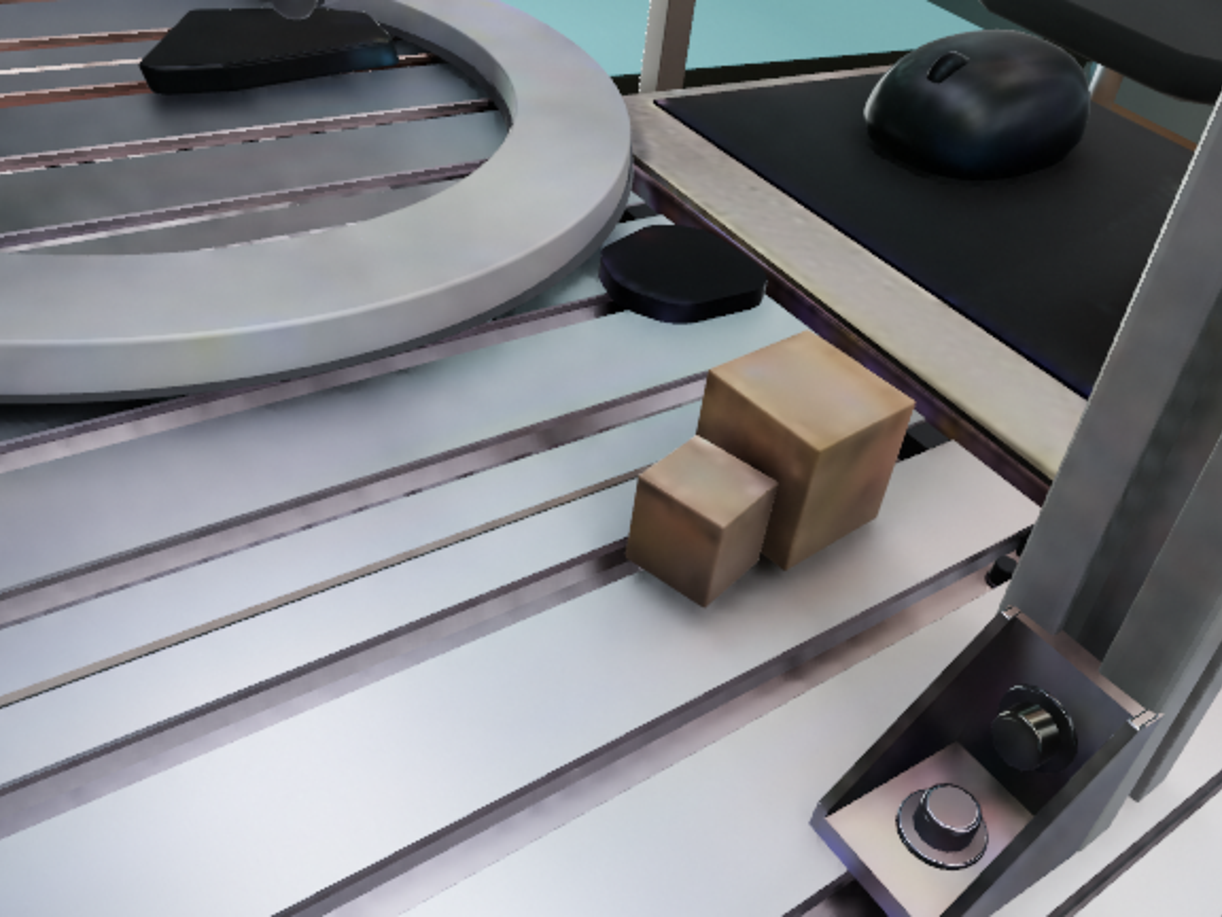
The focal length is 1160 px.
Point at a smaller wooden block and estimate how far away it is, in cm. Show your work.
Pixel: (720, 502)
Endpoints: (662, 581), (734, 456)
Size in pixels = sqrt((734 - 662)^2 + (581 - 456)^2) = 144 px
True size: about 2.8 cm
Distance from the camera = focal length * true size / size in pixels = 1160 * 2.8 / 144 = 22.6 cm
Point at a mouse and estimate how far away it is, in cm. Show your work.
Pixel: (1017, 122)
Endpoints: (866, 105), (1090, 105)
Size in pixels = 1090 - 866 = 224 px
True size: about 8.2 cm
Distance from the camera = focal length * true size / size in pixels = 1160 * 8.2 / 224 = 42.5 cm
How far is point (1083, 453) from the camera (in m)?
0.167
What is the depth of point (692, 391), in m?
0.290
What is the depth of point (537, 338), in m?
0.283
